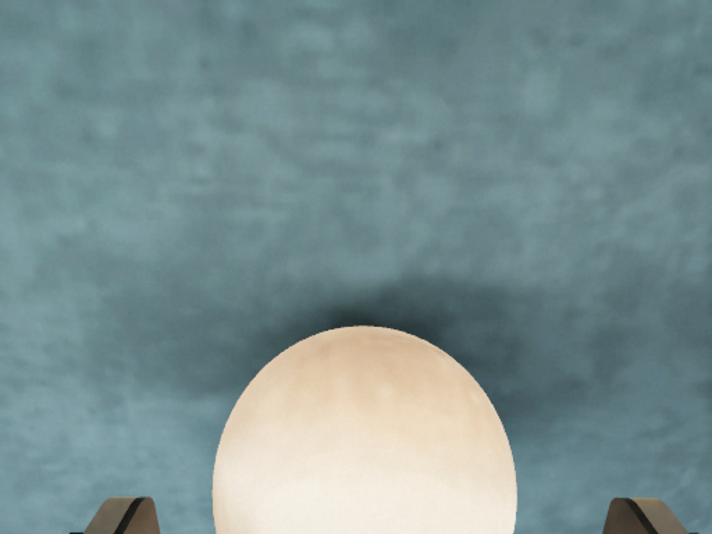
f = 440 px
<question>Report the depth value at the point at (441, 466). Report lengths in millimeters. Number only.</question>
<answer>71</answer>
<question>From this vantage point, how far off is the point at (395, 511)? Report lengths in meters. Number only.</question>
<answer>0.067</answer>
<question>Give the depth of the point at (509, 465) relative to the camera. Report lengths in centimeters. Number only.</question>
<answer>8.4</answer>
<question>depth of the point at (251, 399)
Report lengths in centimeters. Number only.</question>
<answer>8.6</answer>
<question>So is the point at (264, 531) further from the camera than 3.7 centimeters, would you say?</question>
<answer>yes</answer>
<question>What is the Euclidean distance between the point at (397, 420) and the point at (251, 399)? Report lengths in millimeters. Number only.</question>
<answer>30</answer>
